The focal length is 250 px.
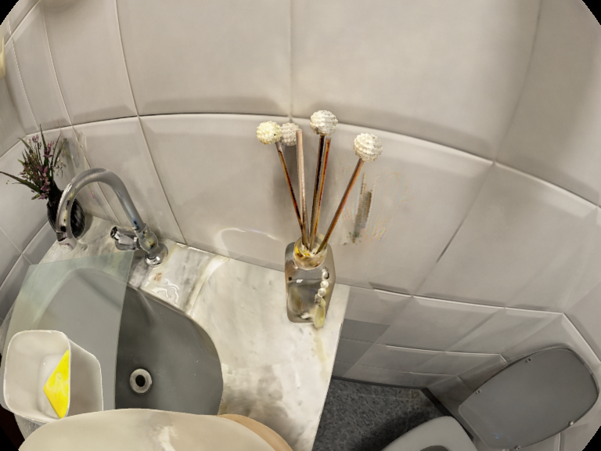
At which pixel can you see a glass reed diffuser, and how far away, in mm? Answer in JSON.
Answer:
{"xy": [304, 291], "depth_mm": 269}

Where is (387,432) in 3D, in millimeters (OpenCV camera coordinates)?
(379, 900, 771)

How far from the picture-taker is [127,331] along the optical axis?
0.435m

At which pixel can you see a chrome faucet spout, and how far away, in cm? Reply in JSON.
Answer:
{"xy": [149, 243], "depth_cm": 37.3}

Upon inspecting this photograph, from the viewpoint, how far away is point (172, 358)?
41.3cm

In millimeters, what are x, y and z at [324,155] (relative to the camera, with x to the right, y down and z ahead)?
(20, -58, 199)

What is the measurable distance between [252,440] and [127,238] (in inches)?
15.55

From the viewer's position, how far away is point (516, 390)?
38.3 cm

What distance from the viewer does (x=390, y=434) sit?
76.1cm

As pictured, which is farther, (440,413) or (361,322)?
(440,413)

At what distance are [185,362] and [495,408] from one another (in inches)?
33.05

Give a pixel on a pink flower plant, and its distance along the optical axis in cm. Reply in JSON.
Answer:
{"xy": [53, 193], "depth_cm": 34.7}

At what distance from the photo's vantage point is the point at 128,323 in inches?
17.43

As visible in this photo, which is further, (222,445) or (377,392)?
(377,392)

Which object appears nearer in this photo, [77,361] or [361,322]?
[77,361]

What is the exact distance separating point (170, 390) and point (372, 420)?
892 mm

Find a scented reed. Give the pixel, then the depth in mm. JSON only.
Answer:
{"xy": [321, 183], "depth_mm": 216}

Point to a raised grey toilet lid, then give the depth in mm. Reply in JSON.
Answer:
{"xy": [500, 412], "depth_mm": 406}

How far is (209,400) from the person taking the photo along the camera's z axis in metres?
0.353

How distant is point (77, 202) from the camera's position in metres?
0.412

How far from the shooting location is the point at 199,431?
78 millimetres

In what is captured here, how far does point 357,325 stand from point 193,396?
0.363 meters
